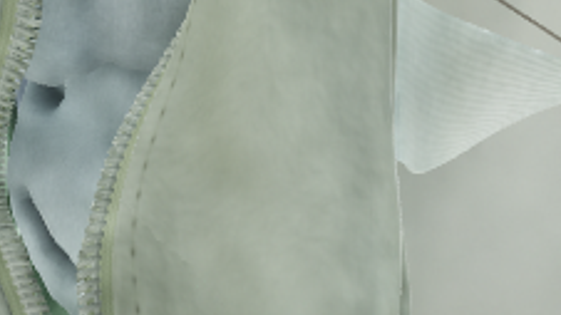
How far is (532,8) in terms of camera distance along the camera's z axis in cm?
29.6

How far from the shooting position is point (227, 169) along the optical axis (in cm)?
14.0

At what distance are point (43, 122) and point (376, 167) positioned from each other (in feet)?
0.385

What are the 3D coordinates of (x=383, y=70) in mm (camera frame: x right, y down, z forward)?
(13, -11, 138)

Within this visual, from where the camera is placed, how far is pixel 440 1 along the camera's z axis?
0.976 feet

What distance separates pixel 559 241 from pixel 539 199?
0.012 metres

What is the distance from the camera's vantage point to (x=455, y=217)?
0.291 metres

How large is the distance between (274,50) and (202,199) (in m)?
0.022

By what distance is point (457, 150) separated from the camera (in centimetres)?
18.3

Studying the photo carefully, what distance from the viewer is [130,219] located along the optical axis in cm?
14.4

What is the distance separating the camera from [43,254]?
0.778ft

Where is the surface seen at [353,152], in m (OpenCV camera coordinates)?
(0.009, -0.001, 0.134)

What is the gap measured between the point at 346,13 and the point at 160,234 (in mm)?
37

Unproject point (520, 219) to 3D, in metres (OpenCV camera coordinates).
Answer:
(0.063, 0.016, 0.290)

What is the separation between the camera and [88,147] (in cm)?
23.0

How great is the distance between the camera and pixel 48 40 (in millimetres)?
224
